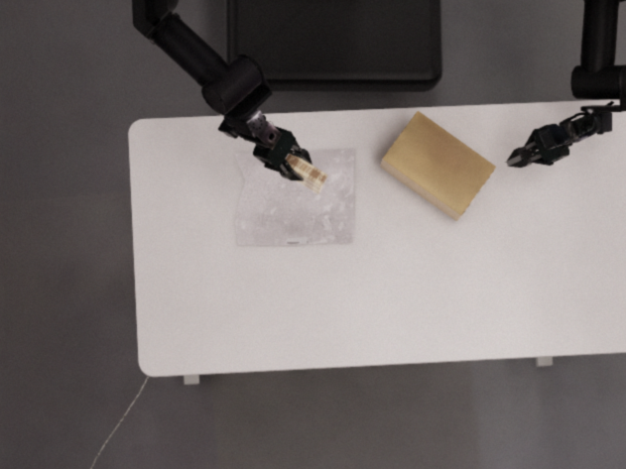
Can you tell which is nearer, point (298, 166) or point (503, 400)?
point (298, 166)

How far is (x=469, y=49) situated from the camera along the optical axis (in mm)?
5608

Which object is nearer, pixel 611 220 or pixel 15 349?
pixel 611 220

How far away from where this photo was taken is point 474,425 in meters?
5.425

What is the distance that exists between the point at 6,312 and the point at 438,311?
132.1 centimetres

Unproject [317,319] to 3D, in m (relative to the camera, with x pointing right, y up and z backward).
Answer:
(0.011, -0.196, -4.641)

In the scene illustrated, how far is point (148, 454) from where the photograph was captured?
5350 millimetres

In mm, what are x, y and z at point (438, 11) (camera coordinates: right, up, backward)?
(332, 594, -5382)

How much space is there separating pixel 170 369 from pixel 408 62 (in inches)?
47.67

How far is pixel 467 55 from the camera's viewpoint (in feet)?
18.388

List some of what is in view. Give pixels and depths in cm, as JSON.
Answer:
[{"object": "beige plaid box", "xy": [312, 175], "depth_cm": 445.9}, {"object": "brown cardboard carton", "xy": [451, 177], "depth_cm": 460.5}]

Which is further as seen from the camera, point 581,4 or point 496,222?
point 581,4

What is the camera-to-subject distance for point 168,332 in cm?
461.2

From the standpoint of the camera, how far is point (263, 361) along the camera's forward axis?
15.148 ft

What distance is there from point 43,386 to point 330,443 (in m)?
0.779

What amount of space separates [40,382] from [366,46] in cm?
124.1

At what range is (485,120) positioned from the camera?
474.4 cm

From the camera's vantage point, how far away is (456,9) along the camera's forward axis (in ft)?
18.457
